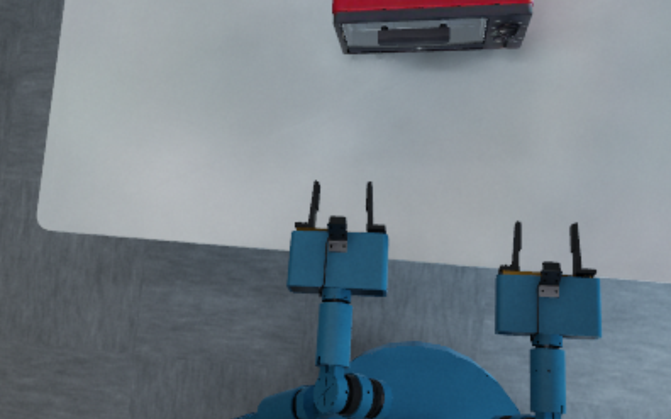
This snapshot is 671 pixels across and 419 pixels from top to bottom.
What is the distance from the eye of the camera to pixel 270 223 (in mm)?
1464

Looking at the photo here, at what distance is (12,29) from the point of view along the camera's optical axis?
7.810ft

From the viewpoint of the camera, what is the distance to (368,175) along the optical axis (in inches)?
57.24

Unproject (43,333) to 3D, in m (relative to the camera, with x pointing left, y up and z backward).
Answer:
(0.898, -0.380, -2.244)

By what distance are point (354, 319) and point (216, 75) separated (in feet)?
2.98

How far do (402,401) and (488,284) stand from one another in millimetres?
469

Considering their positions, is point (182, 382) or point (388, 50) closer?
point (388, 50)

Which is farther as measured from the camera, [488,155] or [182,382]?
[182,382]

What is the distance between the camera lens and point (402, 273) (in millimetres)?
2143

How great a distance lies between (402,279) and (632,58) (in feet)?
3.05

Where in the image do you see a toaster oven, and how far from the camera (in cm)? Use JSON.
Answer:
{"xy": [399, 2], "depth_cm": 127.9}

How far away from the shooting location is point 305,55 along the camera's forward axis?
4.914 ft

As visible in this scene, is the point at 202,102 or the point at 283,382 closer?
the point at 202,102

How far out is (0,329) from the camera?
2.26 m

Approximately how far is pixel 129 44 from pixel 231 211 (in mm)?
419

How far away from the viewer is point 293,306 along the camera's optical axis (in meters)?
2.17

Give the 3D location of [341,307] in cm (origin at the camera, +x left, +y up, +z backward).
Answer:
(-0.8, -13.8, -105.5)

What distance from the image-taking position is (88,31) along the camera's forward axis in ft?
5.12
